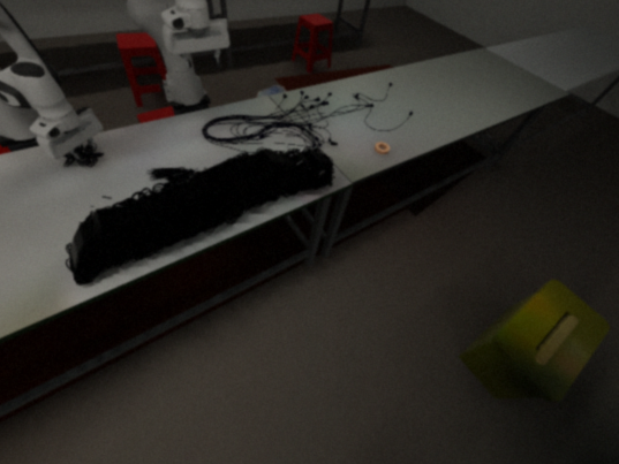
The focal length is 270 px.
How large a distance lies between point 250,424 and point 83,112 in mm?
1404

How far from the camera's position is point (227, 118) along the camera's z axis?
1.27 m

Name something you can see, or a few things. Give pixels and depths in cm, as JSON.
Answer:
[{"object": "red stool", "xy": [131, 45], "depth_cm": 213.4}]

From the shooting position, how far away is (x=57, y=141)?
890 millimetres

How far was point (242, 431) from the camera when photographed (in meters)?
1.21

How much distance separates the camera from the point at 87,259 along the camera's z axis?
70.7 centimetres

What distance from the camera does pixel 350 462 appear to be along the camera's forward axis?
118.8 cm

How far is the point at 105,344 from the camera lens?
1.34 meters

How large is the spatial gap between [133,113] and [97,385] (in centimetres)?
213.2

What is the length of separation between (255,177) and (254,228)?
195mm

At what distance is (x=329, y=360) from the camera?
141.2 cm

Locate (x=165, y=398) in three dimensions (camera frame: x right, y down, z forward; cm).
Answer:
(-65.0, 75.8, 124.3)

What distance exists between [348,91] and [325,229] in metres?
0.86

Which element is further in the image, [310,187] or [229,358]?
[229,358]

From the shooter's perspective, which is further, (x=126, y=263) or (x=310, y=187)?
(x=310, y=187)

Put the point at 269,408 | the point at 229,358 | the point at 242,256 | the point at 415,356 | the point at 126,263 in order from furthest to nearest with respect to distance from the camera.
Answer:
the point at 242,256
the point at 415,356
the point at 229,358
the point at 269,408
the point at 126,263

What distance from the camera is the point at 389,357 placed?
145.6 centimetres

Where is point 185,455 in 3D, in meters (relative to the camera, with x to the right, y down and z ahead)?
(-0.515, 0.932, 1.141)
